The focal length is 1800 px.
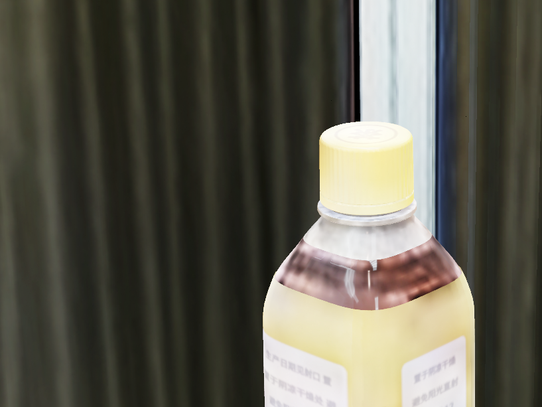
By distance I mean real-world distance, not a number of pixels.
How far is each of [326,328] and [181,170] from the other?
0.57 metres

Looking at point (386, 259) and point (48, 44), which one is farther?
point (48, 44)

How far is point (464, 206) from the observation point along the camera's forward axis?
1.16m

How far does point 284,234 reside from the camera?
3.839ft

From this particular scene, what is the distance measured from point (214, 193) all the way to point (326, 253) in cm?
57.4

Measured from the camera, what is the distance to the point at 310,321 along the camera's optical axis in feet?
1.88

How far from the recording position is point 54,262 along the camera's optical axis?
112.4 cm

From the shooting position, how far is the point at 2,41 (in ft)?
3.50

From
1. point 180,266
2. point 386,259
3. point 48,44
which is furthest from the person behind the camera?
point 180,266

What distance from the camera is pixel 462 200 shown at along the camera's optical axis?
1161 millimetres

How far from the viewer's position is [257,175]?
1.15 metres

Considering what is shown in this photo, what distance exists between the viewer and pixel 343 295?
1.849 feet

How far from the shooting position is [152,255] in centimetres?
114.4

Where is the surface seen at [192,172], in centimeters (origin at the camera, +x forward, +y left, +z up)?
(113.3, 5.0, 1.9)

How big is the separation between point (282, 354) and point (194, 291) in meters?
0.58

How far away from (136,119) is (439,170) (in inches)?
8.02

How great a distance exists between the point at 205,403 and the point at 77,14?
10.96 inches

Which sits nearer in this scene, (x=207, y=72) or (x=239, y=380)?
(x=207, y=72)

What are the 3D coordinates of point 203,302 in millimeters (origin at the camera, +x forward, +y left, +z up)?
(1166, 43, -64)

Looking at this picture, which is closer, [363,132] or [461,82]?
[363,132]

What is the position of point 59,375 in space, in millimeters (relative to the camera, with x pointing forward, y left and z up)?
(1150, 135, -110)

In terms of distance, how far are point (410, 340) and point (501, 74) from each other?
57.4 cm

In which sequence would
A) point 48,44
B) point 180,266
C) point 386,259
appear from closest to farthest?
point 386,259 < point 48,44 < point 180,266
